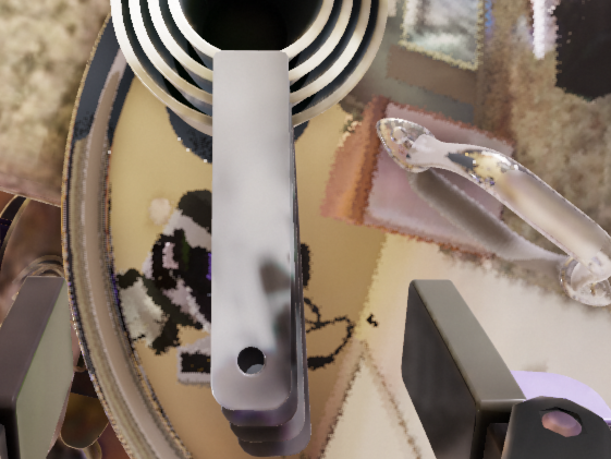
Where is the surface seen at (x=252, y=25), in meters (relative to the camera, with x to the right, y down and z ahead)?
(-0.018, -0.068, 0.238)

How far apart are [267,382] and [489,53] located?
0.16 meters

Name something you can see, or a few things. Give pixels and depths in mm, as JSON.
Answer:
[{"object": "nested metal cups", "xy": [229, 25], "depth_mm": 237}]

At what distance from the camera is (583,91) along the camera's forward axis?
0.29m

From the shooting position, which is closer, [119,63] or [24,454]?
[24,454]

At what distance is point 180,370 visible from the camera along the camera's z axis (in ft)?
0.85

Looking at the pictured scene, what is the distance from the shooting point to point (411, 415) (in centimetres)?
27.4

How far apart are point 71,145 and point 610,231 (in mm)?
201

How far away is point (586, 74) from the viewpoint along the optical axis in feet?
0.95

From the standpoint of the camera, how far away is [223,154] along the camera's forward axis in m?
0.19

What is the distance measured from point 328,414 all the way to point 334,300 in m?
0.04

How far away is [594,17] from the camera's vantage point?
29.3 cm

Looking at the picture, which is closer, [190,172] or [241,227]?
[241,227]

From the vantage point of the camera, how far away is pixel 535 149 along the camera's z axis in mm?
280

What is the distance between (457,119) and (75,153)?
0.14 metres

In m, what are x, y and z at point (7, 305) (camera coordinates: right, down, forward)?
(-0.297, 0.077, 0.706)

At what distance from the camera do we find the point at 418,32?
27.1cm

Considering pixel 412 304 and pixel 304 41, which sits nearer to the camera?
pixel 412 304
